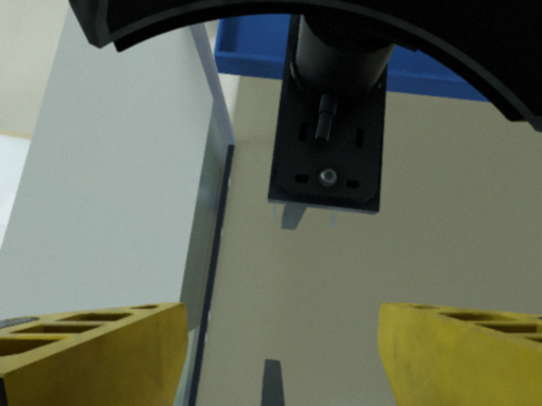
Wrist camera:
Of the two, point (192, 93) and point (408, 358), the farther is point (192, 93).
Measured from the camera, the farther of point (414, 370) and point (3, 272) is point (3, 272).
Judging by eye, point (165, 346) is 7.7 centimetres from the camera.
Along the camera's viewing axis, point (375, 23) is 1.6 centimetres out.
The camera is separated from point (422, 383) by 6.9 centimetres.
Straight-line distance, point (422, 383) to point (3, 272): 58.1 centimetres.
